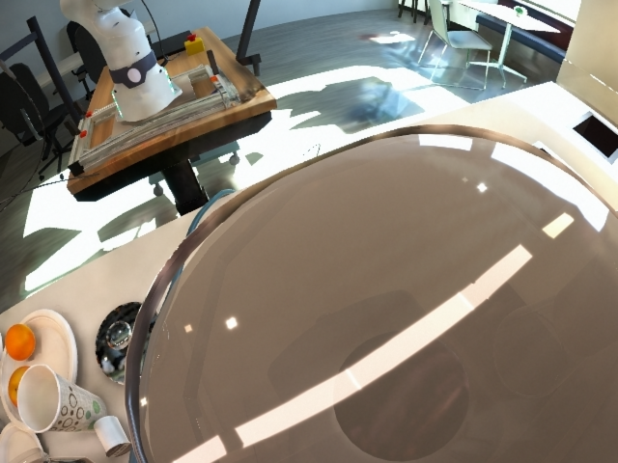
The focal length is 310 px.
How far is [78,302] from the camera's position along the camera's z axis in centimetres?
43.3

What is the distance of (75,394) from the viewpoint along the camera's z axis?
0.270 metres

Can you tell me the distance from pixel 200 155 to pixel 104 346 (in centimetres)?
161.5

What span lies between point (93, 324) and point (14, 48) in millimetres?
794

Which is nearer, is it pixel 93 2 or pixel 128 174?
pixel 93 2

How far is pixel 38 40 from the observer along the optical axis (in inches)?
21.64

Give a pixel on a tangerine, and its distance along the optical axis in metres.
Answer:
(22, 344), 0.335 metres

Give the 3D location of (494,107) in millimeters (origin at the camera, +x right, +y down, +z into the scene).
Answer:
(517, -345, 713)

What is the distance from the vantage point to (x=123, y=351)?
0.360 metres

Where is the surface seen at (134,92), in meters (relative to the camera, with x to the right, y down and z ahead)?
(-0.403, -0.323, 0.593)

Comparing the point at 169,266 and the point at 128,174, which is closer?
the point at 169,266

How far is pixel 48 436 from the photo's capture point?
0.285 m

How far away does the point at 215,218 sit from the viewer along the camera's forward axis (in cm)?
7.6

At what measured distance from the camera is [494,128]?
0.649 metres

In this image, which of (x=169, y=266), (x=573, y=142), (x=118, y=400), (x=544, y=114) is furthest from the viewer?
(x=544, y=114)

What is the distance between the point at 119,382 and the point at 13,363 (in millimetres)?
281

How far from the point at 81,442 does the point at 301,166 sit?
1.647 feet

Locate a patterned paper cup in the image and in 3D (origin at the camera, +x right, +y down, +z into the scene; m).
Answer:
[53, 392], at (-0.349, 0.220, 0.284)

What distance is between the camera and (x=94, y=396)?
315 millimetres
